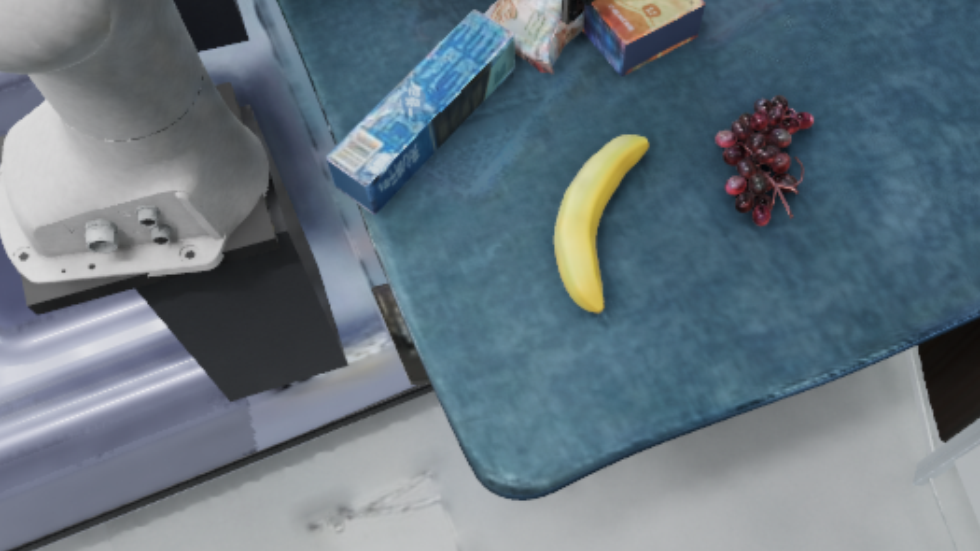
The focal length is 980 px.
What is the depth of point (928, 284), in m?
0.916
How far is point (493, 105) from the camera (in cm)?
94.1
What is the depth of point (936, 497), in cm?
155.9
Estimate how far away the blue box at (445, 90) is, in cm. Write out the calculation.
Physical size ≈ 21.5 cm
Edge pixels: (343, 193), (507, 29)
Apparent size = sqrt((507 - 343)^2 + (193 - 29)^2) = 232 px
Distance = focal length * physical size / apparent size = 980 * 21.5 / 232 = 90.8 cm
